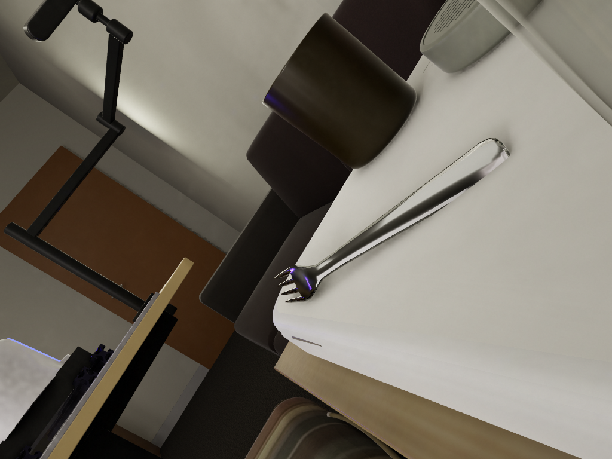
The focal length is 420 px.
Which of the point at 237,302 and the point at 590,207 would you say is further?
the point at 237,302

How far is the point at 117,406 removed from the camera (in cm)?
63.1

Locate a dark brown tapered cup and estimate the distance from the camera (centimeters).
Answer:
[320,84], 31.4 centimeters

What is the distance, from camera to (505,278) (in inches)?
5.00

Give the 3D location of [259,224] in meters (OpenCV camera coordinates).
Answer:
(-0.206, -0.023, 1.880)

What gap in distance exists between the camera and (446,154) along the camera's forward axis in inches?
8.80

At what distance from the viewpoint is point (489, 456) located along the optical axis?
5.86 inches

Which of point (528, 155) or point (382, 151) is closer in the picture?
point (528, 155)

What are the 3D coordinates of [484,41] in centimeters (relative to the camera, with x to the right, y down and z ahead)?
(10.8, -11.4, 25.5)

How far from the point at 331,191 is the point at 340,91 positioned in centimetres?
115.7

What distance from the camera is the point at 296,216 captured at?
194.2 centimetres

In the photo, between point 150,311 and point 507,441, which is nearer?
point 507,441

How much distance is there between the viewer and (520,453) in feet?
0.458

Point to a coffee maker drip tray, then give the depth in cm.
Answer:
(476, 37), 25.6 cm

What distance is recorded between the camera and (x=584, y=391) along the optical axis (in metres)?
0.088

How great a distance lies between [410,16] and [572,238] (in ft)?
2.552

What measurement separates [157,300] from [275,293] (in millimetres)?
783

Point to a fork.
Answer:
(379,229)

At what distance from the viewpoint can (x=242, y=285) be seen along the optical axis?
1.817 meters

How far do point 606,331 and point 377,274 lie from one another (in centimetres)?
12.0
